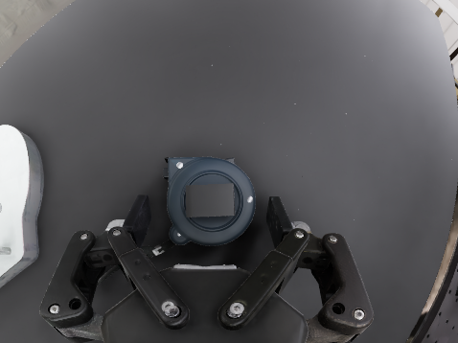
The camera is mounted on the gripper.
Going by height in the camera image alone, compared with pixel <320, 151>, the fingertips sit lower.
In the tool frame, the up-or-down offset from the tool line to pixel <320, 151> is 0.023 m up.
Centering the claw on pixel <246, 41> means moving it 0.044 m to the right and 0.123 m up.
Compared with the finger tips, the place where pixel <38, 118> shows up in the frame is higher.
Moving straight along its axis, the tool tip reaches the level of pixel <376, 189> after 0.007 m.
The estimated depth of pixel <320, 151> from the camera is 0.191 m.
